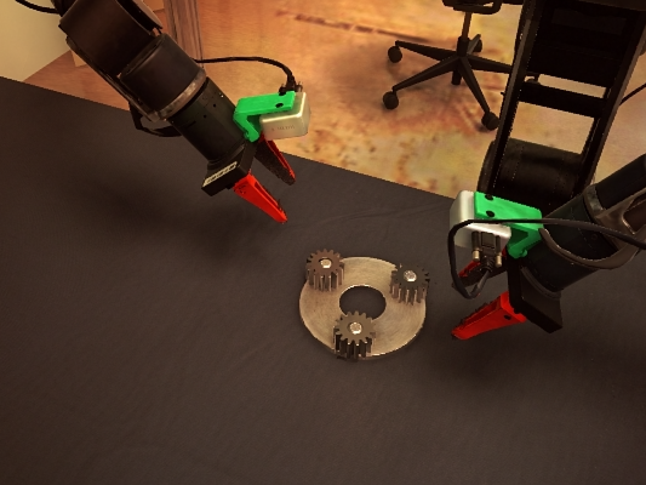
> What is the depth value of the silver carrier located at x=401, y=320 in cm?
64.9cm
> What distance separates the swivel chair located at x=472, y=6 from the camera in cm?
228.7cm
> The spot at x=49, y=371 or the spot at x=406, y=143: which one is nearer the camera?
the spot at x=49, y=371
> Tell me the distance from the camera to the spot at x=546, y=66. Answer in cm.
92.9cm
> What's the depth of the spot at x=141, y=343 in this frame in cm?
63.7cm
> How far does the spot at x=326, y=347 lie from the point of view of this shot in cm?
62.8cm
